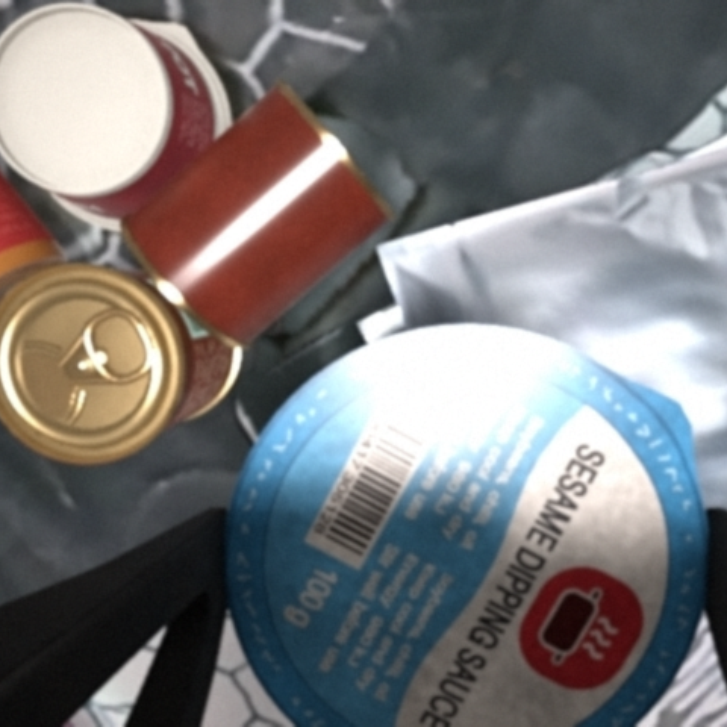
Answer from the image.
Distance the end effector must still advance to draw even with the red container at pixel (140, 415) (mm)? Approximately 77 mm.
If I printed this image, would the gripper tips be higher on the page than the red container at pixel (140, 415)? No.
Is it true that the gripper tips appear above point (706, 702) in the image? Yes.
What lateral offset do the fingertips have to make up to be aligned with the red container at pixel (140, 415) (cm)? Left: 9 cm.
